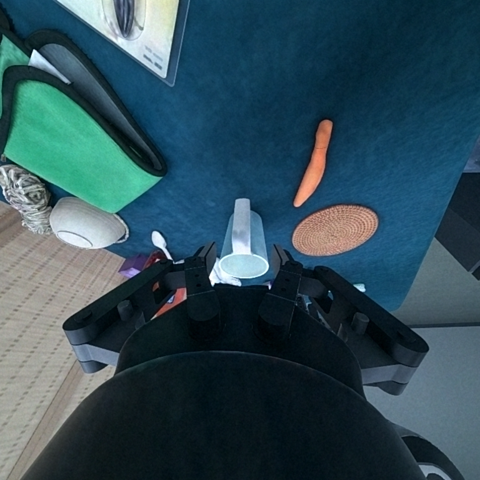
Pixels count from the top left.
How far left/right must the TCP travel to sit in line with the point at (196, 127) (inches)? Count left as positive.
+2.4
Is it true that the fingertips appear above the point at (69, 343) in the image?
yes
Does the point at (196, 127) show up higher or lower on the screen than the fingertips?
higher
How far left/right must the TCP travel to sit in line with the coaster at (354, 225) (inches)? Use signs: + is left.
-8.2
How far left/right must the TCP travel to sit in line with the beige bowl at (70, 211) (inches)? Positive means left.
+12.1
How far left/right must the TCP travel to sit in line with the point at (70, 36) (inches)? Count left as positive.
+6.3
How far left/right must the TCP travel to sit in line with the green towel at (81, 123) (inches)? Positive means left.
+7.2
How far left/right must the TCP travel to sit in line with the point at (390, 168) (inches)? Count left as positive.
-7.9
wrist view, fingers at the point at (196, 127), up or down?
up
